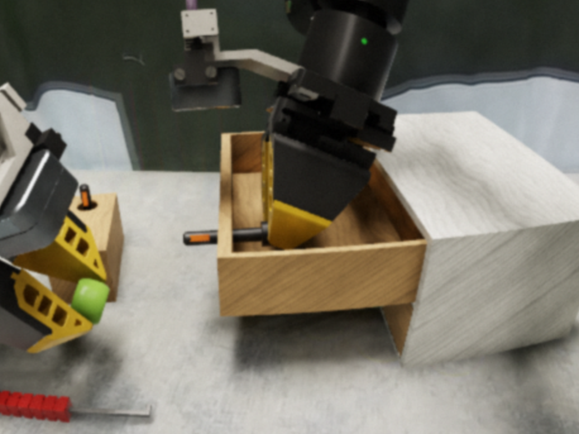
Please report the distance between the lens and the hook located at (18,401). Measure in cm. A rough figure will do. Say it as you would aloud.
twenty-four centimetres
checking depth order, the point at (515,182) or the point at (51,390) nearer the camera?
the point at (51,390)
Work out how far the point at (312,90) is from the camera's viewpoint. Measure in cm. A rough figure will do. Say it as you would aloud.
twenty-three centimetres
Looking at this photo, what's the depth of the point at (347,100) in cm? A rough figure will do. Say it as you would aloud.
twenty-four centimetres
Say which is nearer to the lens: the point at (19,104) or the point at (166,328).
the point at (19,104)
